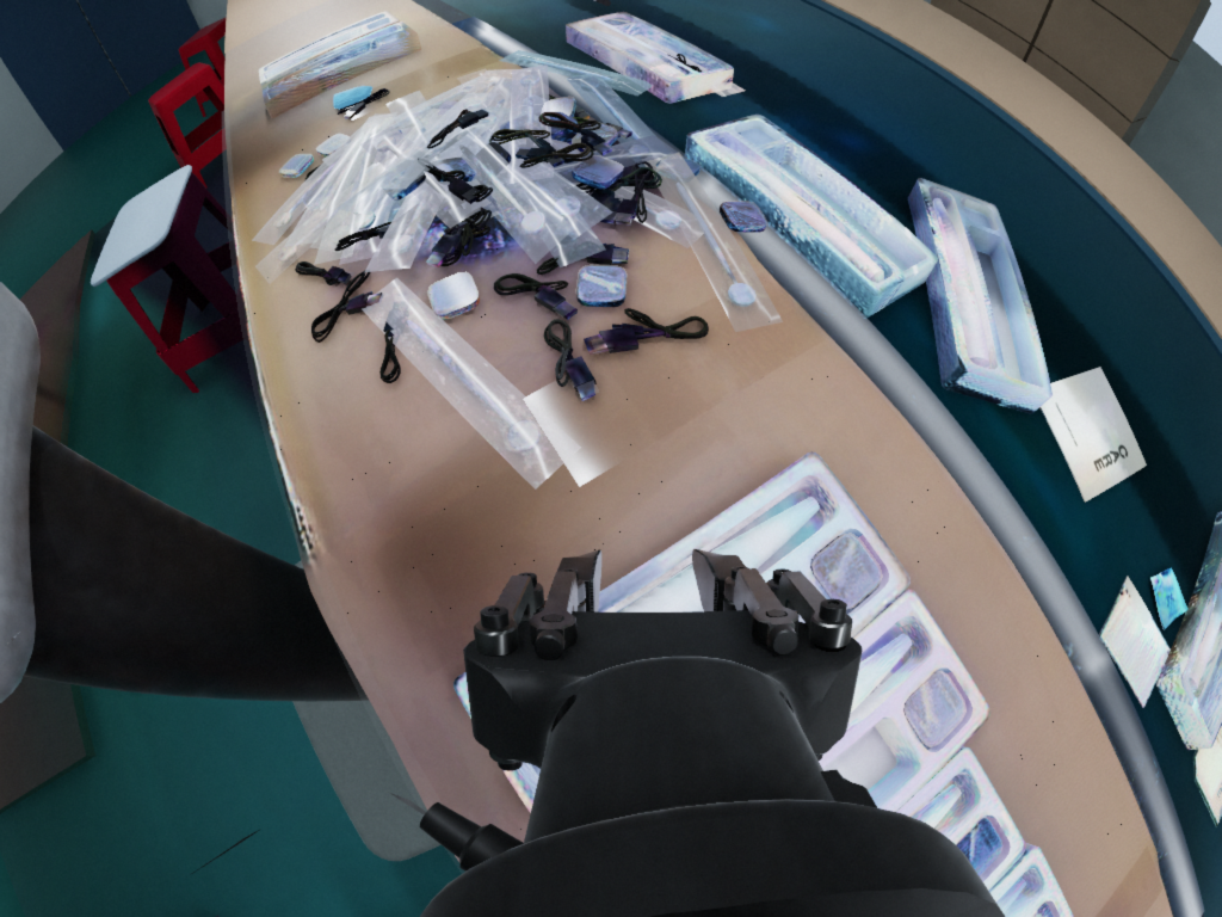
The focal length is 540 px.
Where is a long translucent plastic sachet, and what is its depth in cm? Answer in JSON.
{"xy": [508, 423], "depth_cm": 36.2}
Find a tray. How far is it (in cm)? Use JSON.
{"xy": [977, 349], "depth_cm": 37.3}
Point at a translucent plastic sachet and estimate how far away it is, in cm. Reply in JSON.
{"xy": [407, 226], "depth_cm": 40.7}
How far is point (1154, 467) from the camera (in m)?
0.36
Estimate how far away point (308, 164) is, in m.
0.52
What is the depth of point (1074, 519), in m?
0.34
